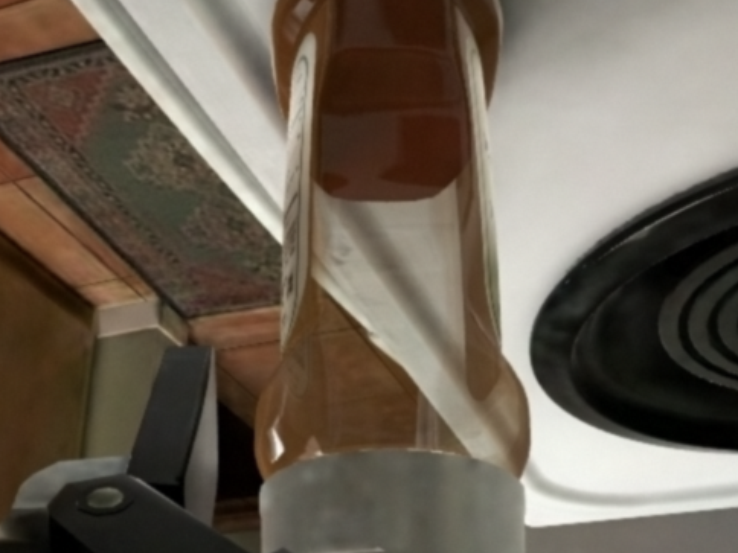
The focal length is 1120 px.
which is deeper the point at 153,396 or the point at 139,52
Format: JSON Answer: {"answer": "point at 139,52"}
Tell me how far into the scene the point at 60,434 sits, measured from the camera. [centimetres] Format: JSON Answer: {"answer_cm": 202.7}
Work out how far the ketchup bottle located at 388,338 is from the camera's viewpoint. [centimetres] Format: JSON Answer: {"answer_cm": 20.7}
